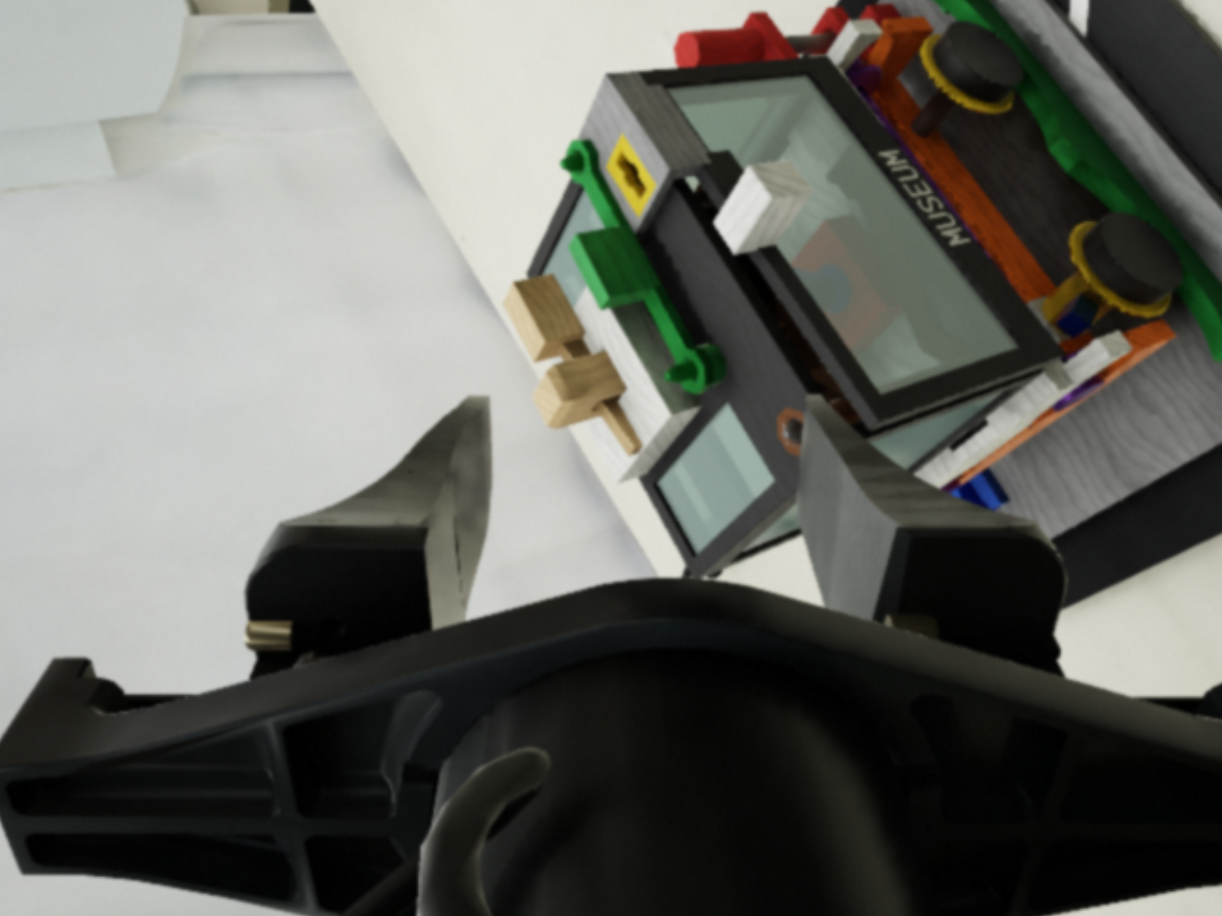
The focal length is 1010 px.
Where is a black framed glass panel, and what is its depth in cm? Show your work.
Location: (890, 261)
Opposite edges: (669, 67), (939, 405)
Span in pixels = √((939 - 669)² + (405 - 67)²) = 433 px
Real span ≈ 14.9 cm
Depth = focal length × real span / span in pixels = 1010 × 14.9 / 433 = 34.8 cm
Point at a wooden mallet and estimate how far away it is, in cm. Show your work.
Location: (547, 335)
Opposite edges: (520, 334), (572, 308)
Span in pixels = √((572 - 520)² + (334 - 308)²) = 58 px
Real span ≈ 2.2 cm
Depth = focal length × real span / span in pixels = 1010 × 2.2 / 58 = 38.3 cm
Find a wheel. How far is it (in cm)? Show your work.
Location: (1127, 243)
Opposite edges: (1099, 221), (1116, 307)
Span in pixels = √((1116 - 1099)² + (307 - 221)²) = 88 px
Real span ≈ 3.2 cm
Depth = focal length × real span / span in pixels = 1010 × 3.2 / 88 = 36.7 cm
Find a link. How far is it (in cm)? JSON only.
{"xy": [616, 269], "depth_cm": 33.7}
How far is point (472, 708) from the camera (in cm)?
11.5
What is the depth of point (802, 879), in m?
0.089
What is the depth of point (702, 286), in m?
0.334
